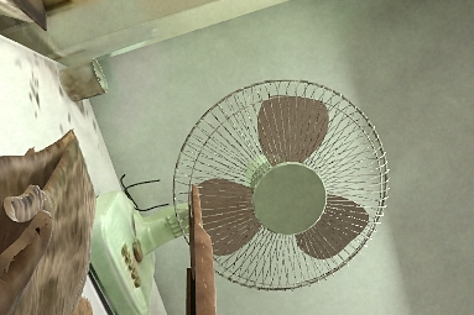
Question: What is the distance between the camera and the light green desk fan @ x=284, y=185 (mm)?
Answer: 681

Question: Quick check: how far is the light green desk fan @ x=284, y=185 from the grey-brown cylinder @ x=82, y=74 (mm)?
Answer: 516

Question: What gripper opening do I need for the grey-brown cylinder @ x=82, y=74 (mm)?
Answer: 77

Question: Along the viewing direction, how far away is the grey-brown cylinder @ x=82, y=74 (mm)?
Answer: 837

